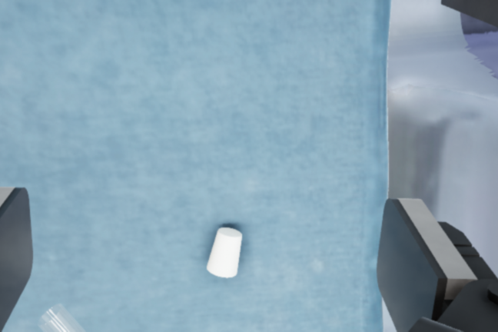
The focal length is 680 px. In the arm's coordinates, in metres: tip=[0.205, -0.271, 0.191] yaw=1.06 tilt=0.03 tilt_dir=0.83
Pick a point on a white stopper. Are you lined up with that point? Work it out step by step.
White stopper: pixel (229, 247)
Spot straight below the gripper: (201, 31)
Error right in the picture: about 0.020 m
Error up in the picture: about -0.131 m
Picture right, in the arm's axes = (cos(yaw), sin(yaw)) = (cos(1.06), sin(1.06)) = (0.489, 0.872)
Picture up, in the arm's axes = (-sin(yaw), cos(yaw)) = (-0.872, 0.489)
Move = error right * picture right + error up * picture up = 0.020 * (0.489, 0.872) + (-0.131) * (-0.872, 0.489) = (0.124, -0.047) m
Goal = tip + move = (0.205, -0.271) + (0.124, -0.047) = (0.329, -0.318) m
Length of the move = sqrt(0.124^2 + (-0.047)^2) = 0.133 m
Lined up (within 0.02 m)? 0.133 >= 0.02, so no
